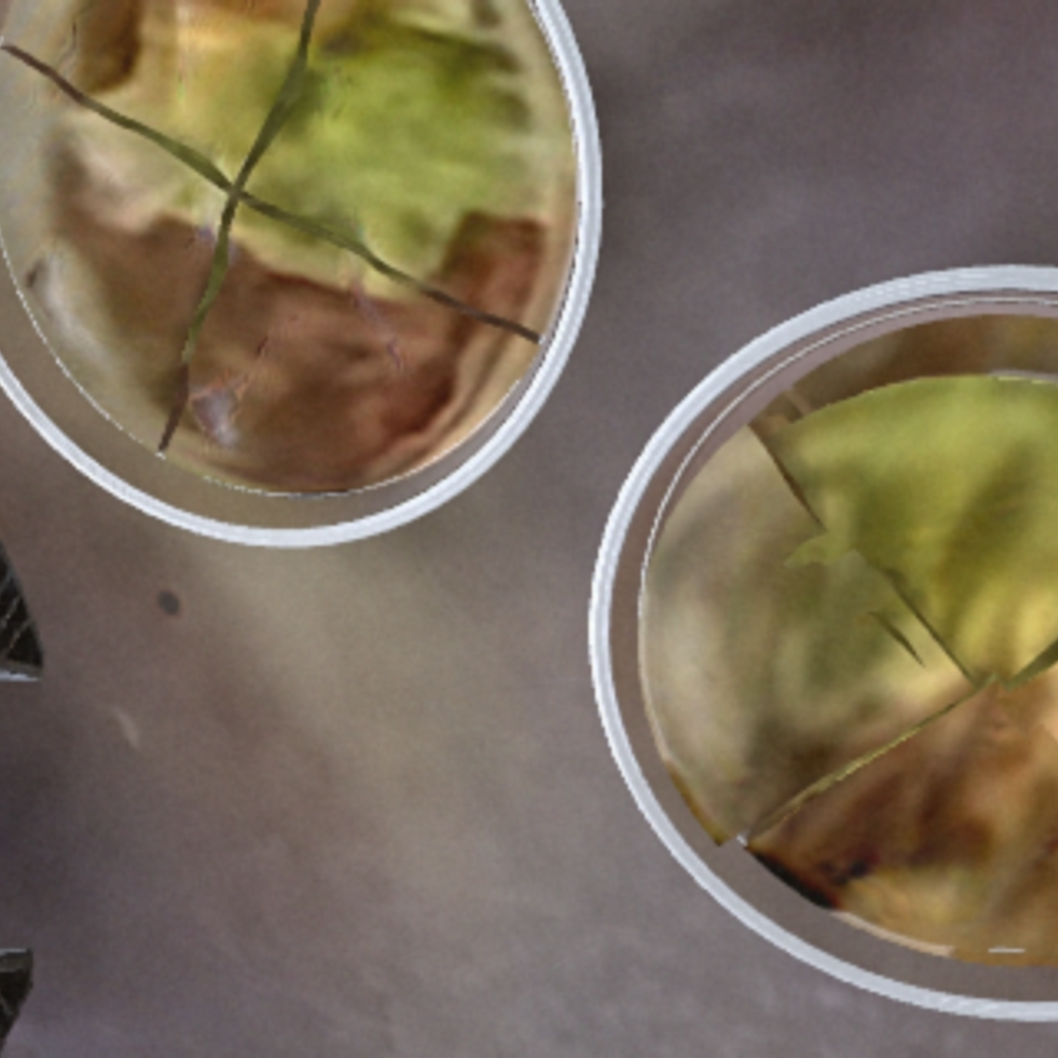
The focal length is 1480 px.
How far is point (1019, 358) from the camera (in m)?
0.280
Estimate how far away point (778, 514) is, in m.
0.275
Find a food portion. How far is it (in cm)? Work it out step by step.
Location: (299, 295)
Opposite edges: (202, 325), (458, 439)
Apparent span = sqrt((458 - 202)^2 + (439 - 325)^2) = 280 px
Real span: about 5.8 cm
Depth = focal length * real span / apparent span = 1480 * 5.8 / 280 = 30.7 cm
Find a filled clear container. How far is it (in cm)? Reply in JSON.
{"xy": [828, 930], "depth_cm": 30.0}
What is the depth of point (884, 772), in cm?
28.9
